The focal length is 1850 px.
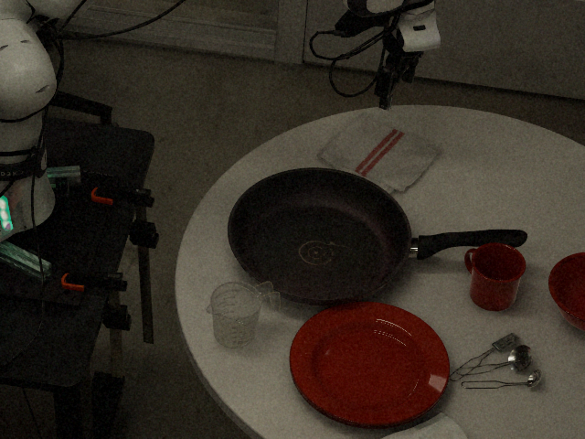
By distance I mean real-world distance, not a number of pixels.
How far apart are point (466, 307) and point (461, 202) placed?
0.825 ft

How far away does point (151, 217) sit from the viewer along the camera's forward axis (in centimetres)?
424.4

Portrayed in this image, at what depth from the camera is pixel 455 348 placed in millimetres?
3039

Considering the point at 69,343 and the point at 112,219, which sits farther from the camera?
the point at 112,219

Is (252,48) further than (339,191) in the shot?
Yes

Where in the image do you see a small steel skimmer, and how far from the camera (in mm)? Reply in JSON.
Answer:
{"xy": [517, 350], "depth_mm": 3023}

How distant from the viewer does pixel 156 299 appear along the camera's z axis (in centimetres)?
406.6

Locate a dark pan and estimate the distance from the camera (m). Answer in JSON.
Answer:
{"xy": [289, 238], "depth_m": 3.191}

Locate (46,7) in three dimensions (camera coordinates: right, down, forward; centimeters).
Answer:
(-36.9, -31.7, 276.8)

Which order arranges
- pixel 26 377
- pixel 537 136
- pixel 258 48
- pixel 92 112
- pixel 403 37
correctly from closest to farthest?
pixel 26 377 < pixel 403 37 < pixel 537 136 < pixel 92 112 < pixel 258 48

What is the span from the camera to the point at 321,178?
3.244 m

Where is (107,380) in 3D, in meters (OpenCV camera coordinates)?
(-0.381, 0.332, 3.802)

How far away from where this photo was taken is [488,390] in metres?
2.981

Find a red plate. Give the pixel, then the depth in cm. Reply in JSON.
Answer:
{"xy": [366, 373], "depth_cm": 297.1}

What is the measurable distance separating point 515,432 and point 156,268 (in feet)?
4.574

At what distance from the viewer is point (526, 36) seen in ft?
14.735

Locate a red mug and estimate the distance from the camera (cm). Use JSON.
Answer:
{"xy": [500, 266], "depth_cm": 313.3}

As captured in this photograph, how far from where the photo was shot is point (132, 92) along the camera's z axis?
454.4 centimetres

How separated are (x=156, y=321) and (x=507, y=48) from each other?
1160mm

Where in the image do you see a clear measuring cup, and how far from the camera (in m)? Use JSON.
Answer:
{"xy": [239, 313], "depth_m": 3.045}

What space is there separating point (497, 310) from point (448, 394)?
205 mm

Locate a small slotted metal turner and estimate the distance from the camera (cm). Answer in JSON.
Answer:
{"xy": [498, 348], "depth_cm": 303.8}

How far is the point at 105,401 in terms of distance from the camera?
12.349ft
